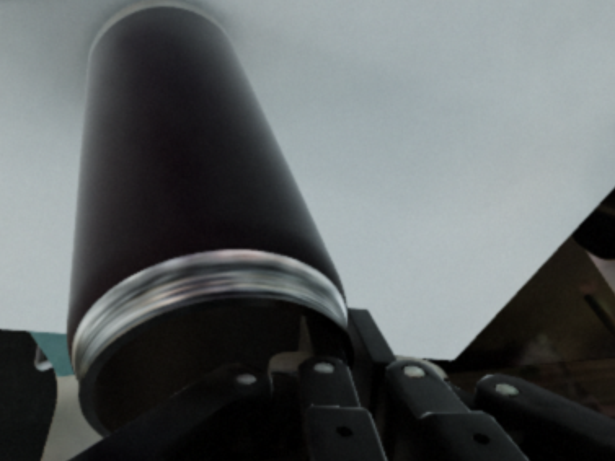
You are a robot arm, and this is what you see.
Q1. What's the depth to the surface at 353,193?
A1. From the viewpoint of this photo, the surface at 353,193 is 15.8 inches away.

Q2. What's the depth to the surface at 113,347?
A2. From the viewpoint of this photo, the surface at 113,347 is 4.8 inches away.

Q3. What's the depth to the surface at 602,70?
A3. From the viewpoint of this photo, the surface at 602,70 is 15.5 inches away.

Q4. What's the depth to the surface at 413,248?
A4. From the viewpoint of this photo, the surface at 413,248 is 18.2 inches away.

Q5. What's the depth to the surface at 362,155?
A5. From the viewpoint of this photo, the surface at 362,155 is 15.0 inches away.

Q6. What's the depth to the surface at 201,85?
A6. From the viewpoint of this photo, the surface at 201,85 is 7.6 inches away.

Q7. Let me know the depth of the surface at 265,65.
A7. Seen from the camera, the surface at 265,65 lies at a depth of 12.4 inches.

